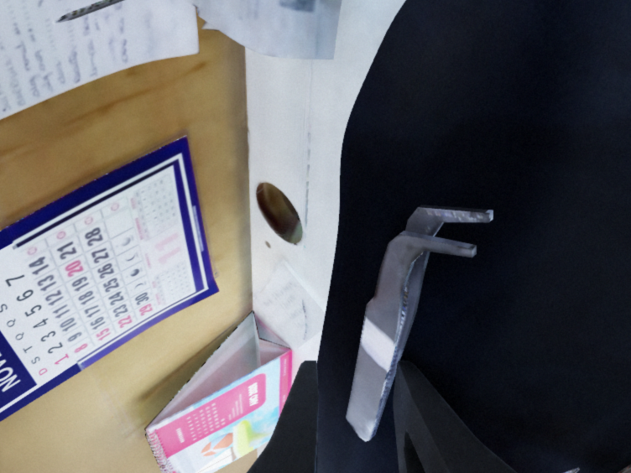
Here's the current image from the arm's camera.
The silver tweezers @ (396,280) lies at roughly 10.4 cm from the camera.
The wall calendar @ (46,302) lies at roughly 39.6 cm from the camera.
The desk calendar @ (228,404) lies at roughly 62.9 cm from the camera.
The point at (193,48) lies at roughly 33.6 cm from the camera.
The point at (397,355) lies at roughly 13.1 cm from the camera.
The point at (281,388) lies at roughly 68.0 cm from the camera.
